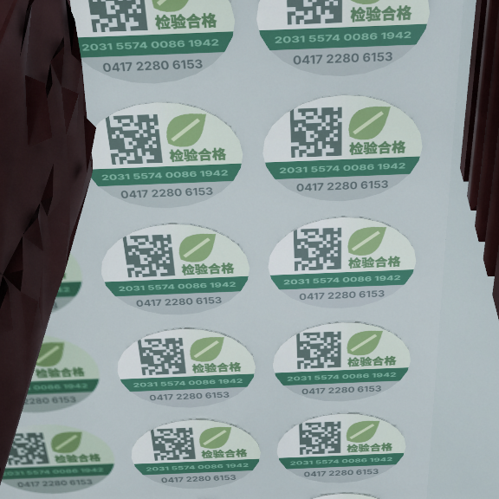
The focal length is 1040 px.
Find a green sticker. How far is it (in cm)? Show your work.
Location: (346, 461)
Edges: (278, 455), (404, 441)
Span in the image = sqrt((404 - 278)**2 + (455 - 441)**2) = 127 px
Physical span ~ 2.3 cm
Depth = focal length * physical span / span in the image = 1040 * 2.3 / 127 = 18.8 cm
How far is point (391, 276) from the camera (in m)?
0.167
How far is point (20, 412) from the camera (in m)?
0.060
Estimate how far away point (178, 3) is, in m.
0.139
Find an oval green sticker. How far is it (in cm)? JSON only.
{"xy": [176, 167], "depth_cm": 15.4}
